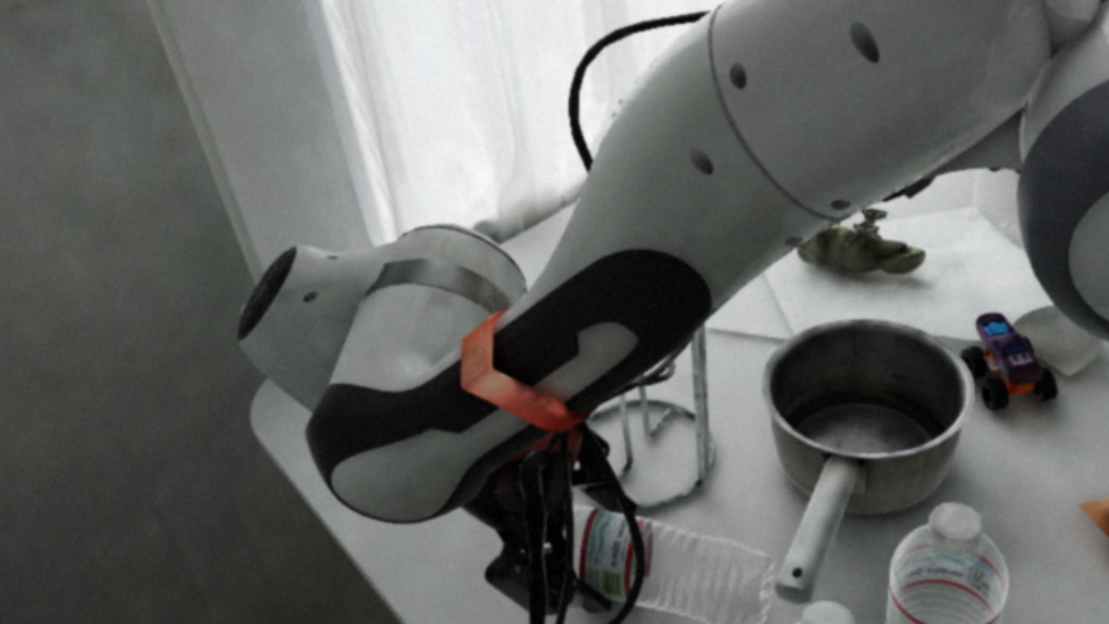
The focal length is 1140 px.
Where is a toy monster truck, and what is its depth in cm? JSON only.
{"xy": [1011, 357], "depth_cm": 92.1}
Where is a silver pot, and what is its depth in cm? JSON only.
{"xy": [856, 427], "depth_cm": 94.3}
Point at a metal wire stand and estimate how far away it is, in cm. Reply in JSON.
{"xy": [705, 438], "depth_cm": 91.1}
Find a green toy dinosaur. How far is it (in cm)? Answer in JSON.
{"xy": [863, 251], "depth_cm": 105.1}
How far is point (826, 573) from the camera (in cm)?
84.9
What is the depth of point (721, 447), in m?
0.964
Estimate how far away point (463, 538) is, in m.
0.940
